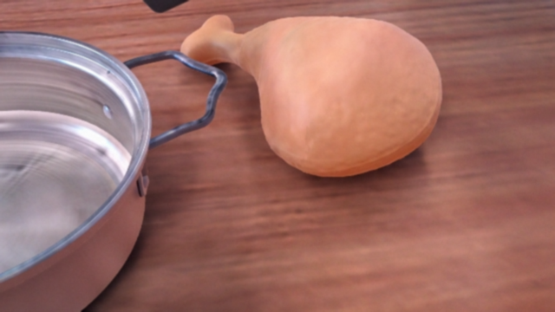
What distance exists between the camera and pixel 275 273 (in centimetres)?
20.4

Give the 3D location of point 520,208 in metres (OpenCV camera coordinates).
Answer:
(0.061, 0.013, 0.215)

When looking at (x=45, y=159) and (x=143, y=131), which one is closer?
(x=143, y=131)

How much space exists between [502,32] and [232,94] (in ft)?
0.298

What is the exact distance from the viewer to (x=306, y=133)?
20.8 cm

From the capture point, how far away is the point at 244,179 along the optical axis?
230mm

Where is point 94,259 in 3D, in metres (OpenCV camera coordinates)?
(-0.041, 0.023, 0.189)

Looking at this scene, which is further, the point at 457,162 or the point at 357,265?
the point at 457,162

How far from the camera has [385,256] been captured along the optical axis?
0.206 metres

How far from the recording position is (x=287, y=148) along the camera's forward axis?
8.45 inches

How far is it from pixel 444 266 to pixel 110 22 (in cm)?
15.4

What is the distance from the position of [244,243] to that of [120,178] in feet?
0.140

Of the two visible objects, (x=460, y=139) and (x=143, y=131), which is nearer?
(x=143, y=131)

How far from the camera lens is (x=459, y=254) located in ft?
0.672

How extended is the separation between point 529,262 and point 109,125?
4.55 inches

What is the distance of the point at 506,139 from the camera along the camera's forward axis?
236 millimetres

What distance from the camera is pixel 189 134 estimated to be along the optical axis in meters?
0.246

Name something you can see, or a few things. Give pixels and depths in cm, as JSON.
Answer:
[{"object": "light orange chicken leg", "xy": [342, 113], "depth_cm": 20.5}]
